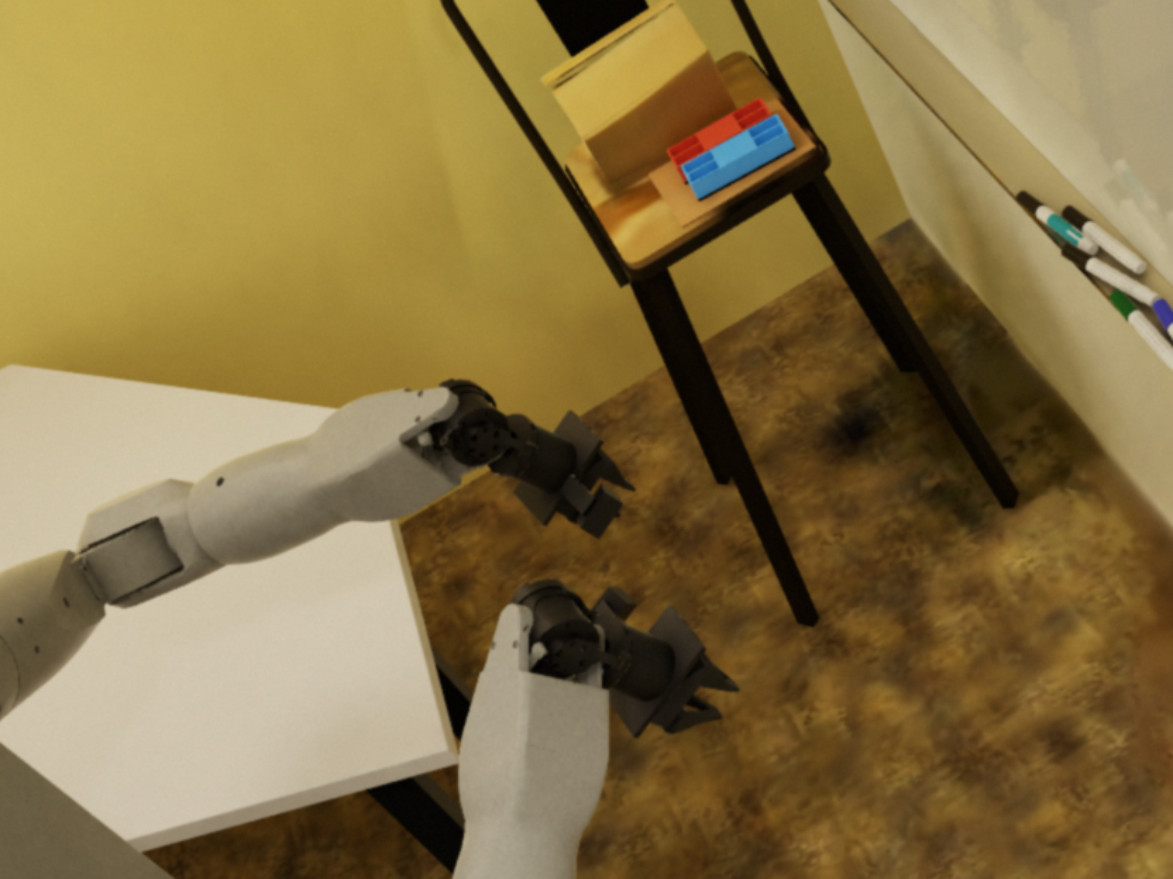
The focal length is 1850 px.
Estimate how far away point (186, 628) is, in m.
2.322
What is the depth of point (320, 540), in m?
2.325
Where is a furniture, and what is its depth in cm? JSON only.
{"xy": [646, 230], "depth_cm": 244.7}
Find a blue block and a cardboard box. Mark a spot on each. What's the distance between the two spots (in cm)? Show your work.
Blue block: pixel (715, 161), depth: about 242.5 cm
Cardboard box: pixel (615, 126), depth: about 247.2 cm
Offset across the image: about 14.5 cm
Depth offset = 247.2 - 242.5 = 4.7 cm
Straight-line distance = sqrt(offset across the image^2 + depth offset^2) = sqrt(14.5^2 + 4.7^2) = 15.2 cm
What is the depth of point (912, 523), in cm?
296.3
